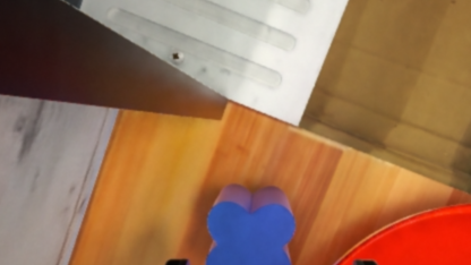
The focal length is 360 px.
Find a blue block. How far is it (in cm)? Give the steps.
Position in the image: (260, 256)
Edge pixels: (210, 234), (292, 238)
Span in pixels = sqrt((292 - 210)**2 + (238 - 234)**2) = 82 px
Physical span ~ 3.3 cm
Distance from the camera = focal length * physical span / span in pixels = 360 * 3.3 / 82 = 14.5 cm
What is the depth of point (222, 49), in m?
0.17
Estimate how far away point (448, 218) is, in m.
0.18
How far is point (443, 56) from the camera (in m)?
0.26
